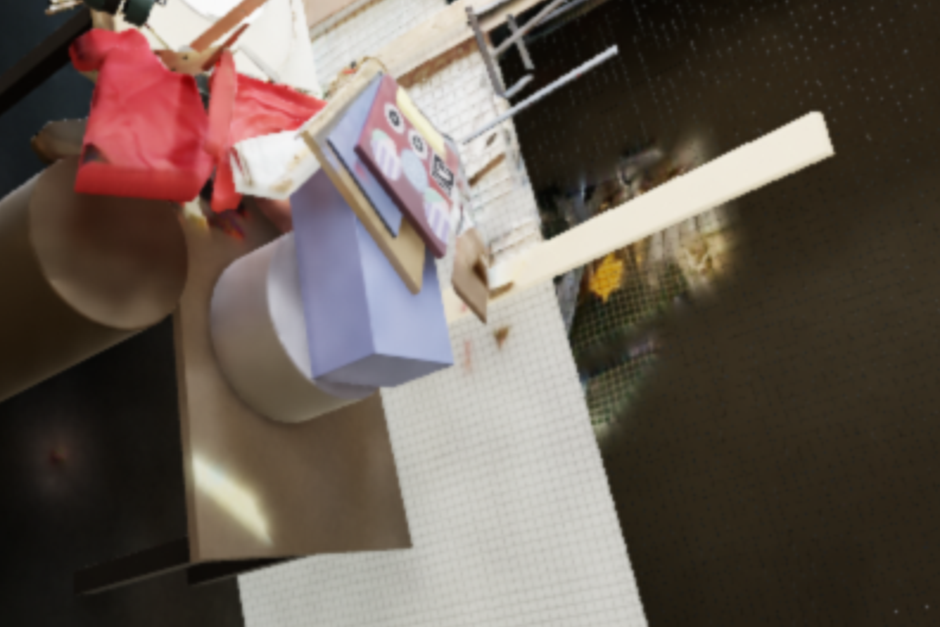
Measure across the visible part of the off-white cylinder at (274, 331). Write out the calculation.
True size ≈ 31.7 cm
Edge pixels: (236, 261), (320, 415)
Size in the image = sqrt((320 - 236)^2 + (415 - 261)^2) = 175 px
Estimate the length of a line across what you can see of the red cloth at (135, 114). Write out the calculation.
True size ≈ 19.6 cm
Edge pixels: (88, 117), (206, 112)
Size in the image = sqrt((206 - 88)^2 + (117 - 112)^2) = 118 px
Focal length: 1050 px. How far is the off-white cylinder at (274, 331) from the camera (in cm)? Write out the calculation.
Distance = focal length * true size / size in the image = 1050 * 31.7 / 175 = 190.2 cm
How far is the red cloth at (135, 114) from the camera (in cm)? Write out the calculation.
Distance = focal length * true size / size in the image = 1050 * 19.6 / 118 = 174.4 cm
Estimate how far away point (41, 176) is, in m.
1.696
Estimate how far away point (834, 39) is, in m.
1.940
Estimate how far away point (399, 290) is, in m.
1.832
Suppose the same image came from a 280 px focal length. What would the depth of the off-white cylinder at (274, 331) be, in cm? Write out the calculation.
Distance = focal length * true size / size in the image = 280 * 31.7 / 175 = 50.7 cm
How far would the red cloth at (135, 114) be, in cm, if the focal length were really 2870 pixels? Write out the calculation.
Distance = focal length * true size / size in the image = 2870 * 19.6 / 118 = 476.7 cm
